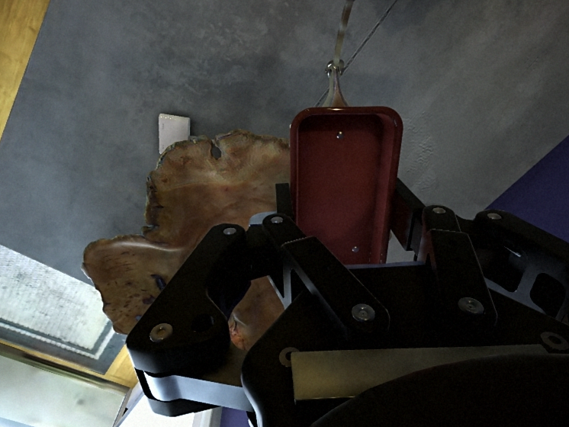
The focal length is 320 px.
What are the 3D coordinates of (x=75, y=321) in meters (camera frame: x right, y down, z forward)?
(-0.924, 0.476, 1.407)

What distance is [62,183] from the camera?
322mm

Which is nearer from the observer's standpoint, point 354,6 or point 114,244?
point 354,6

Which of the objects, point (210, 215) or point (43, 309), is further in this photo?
point (43, 309)

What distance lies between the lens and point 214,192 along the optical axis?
0.306 meters

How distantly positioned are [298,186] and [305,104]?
0.509ft

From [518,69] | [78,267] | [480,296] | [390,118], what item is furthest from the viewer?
[78,267]

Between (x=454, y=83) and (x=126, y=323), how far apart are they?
1.347 ft

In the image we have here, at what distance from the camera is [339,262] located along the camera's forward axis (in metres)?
0.092

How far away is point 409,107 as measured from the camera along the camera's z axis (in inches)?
11.83

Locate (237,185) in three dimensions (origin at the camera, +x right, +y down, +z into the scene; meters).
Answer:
(-0.044, -0.026, 0.298)

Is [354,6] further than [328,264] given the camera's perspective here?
Yes

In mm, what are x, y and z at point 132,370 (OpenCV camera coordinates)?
(-754, 776, 1582)

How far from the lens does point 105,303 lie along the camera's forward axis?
329 mm

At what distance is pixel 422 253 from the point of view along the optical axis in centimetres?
11.7

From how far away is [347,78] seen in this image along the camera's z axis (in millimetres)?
286

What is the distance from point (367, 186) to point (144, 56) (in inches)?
8.95

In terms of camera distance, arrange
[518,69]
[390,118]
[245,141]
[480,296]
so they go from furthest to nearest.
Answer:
[518,69] > [245,141] > [390,118] > [480,296]

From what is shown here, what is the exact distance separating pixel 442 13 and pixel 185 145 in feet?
0.785

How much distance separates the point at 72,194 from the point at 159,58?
6.60 inches

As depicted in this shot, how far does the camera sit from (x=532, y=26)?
0.894 ft

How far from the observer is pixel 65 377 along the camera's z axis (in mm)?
1530

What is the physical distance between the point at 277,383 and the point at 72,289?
1559 mm
